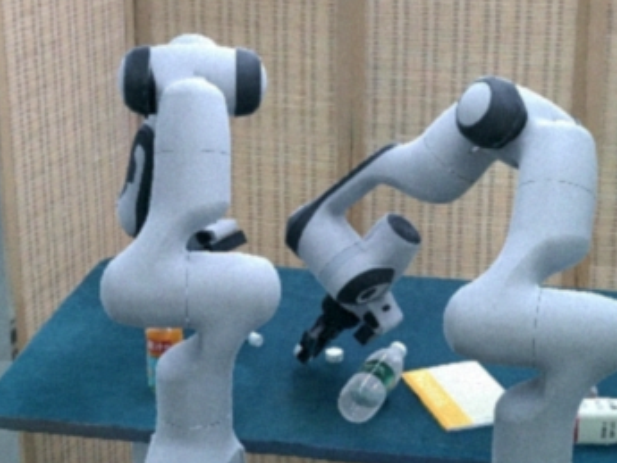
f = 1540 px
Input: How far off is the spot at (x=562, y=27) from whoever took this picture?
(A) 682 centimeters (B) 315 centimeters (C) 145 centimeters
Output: B
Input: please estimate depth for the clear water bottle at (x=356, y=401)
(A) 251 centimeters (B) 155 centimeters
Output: A
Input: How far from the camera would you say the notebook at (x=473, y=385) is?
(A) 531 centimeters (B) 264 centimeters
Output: B
